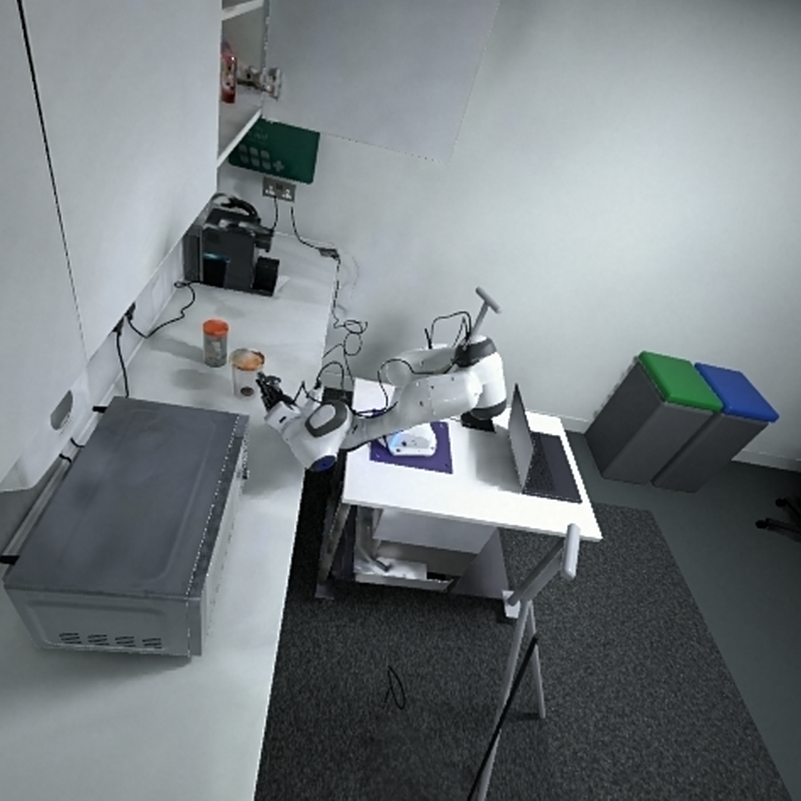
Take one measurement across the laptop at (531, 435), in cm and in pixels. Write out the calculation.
Actual size ~ 43.2 cm
Edges: (514, 384), (553, 499)
Size in the image = sqrt((553 - 514)**2 + (499 - 384)**2) = 121 px
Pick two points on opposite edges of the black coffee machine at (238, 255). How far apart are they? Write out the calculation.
Actual size ~ 28.2 cm
Edges: (232, 289), (247, 215)
Size in the image = sqrt((247 - 232)**2 + (289 - 215)**2) = 76 px
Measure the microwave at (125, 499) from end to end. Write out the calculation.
Actual size ~ 47.7 cm
Edges: (104, 649), (140, 399)
Size in the image = sqrt((140 - 104)**2 + (649 - 399)**2) = 253 px
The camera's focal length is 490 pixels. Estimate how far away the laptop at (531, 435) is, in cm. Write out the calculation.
Depth = focal length * actual size / size in the image = 490 * 43.2 / 121 = 174.9 cm
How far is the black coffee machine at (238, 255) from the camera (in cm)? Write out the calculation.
Depth = focal length * actual size / size in the image = 490 * 28.2 / 76 = 181.8 cm
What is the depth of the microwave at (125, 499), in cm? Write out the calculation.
Depth = focal length * actual size / size in the image = 490 * 47.7 / 253 = 92.4 cm
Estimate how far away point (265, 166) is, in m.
2.060
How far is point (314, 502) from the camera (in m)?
2.352
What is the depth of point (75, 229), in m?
0.498
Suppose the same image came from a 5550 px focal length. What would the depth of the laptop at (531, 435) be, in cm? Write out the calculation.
Depth = focal length * actual size / size in the image = 5550 * 43.2 / 121 = 1981.5 cm
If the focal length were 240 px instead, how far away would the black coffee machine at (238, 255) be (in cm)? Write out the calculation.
Depth = focal length * actual size / size in the image = 240 * 28.2 / 76 = 89.1 cm
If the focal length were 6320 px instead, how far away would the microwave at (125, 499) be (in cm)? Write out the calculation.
Depth = focal length * actual size / size in the image = 6320 * 47.7 / 253 = 1191.6 cm
